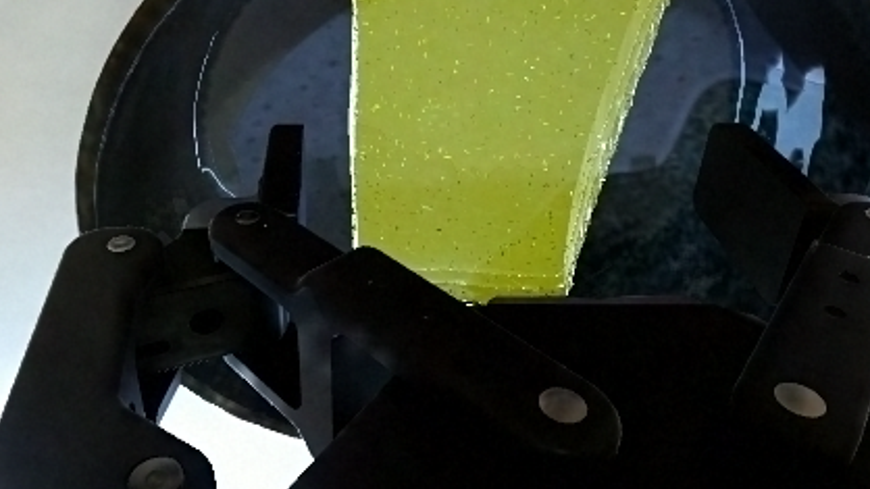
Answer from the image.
Measure how far the yellow sponge sits above or below the gripper's centerline in the wrist view.
up by 1.8 cm
Relative to the gripper, how far over to the left or right is the yellow sponge?
right by 0.3 cm
